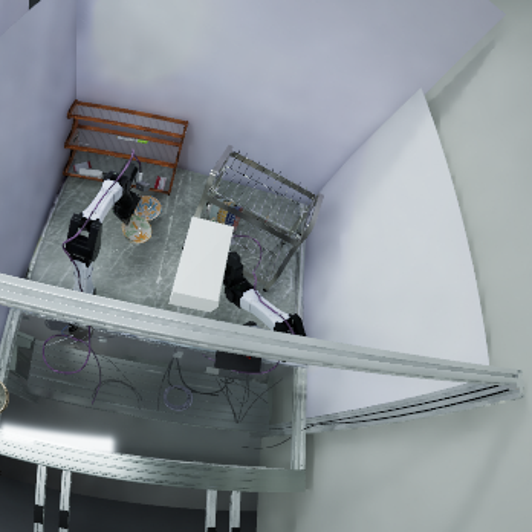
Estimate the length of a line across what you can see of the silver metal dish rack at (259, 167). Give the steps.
Actual size ≈ 37.5 cm
Edge pixels: (203, 193), (299, 245)
Size in pixels = √((299 - 203)² + (245 - 193)²) = 109 px
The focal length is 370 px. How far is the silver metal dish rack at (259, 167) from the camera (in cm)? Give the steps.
Depth = focal length · actual size / size in pixels = 370 · 37.5 / 109 = 127.3 cm
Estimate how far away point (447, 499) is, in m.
0.80
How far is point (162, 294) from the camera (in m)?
1.39
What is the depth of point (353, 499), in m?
1.15
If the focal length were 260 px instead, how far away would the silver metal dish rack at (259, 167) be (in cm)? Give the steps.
Depth = focal length · actual size / size in pixels = 260 · 37.5 / 109 = 89.4 cm
